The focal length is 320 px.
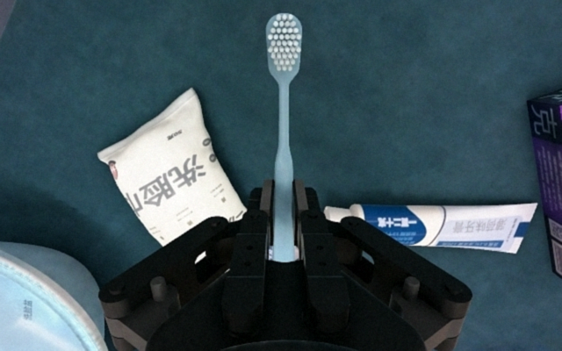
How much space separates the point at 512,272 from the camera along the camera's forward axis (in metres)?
0.339

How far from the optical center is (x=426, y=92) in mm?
283

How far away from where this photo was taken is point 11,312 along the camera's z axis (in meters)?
0.367

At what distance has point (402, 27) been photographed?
10.51 inches

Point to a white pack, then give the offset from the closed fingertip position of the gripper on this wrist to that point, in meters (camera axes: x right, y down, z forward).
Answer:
(162, 194), offset (-0.103, 0.002, 0.088)

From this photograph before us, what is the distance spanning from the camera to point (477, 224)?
0.986ft

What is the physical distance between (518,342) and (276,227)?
1.173ft

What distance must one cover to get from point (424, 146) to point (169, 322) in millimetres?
269

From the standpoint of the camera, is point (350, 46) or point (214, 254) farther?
point (350, 46)

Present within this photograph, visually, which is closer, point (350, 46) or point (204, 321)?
point (204, 321)

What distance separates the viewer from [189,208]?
0.280m

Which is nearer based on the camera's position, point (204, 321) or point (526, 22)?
point (204, 321)

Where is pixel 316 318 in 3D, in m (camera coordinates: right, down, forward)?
(0.010, 0.042, 0.095)

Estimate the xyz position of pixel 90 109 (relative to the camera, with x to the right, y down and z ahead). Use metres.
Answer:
(-0.175, -0.061, 0.296)

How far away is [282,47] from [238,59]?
14.0 centimetres

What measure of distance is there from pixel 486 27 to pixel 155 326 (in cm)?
31.3

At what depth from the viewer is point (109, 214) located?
330 millimetres

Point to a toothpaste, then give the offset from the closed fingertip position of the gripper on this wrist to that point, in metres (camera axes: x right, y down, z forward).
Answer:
(453,232), offset (0.158, 0.039, 0.108)

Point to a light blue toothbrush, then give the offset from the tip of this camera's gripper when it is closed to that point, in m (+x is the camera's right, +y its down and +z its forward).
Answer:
(284, 54), offset (0.000, -0.070, -0.040)

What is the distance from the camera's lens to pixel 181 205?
280 millimetres
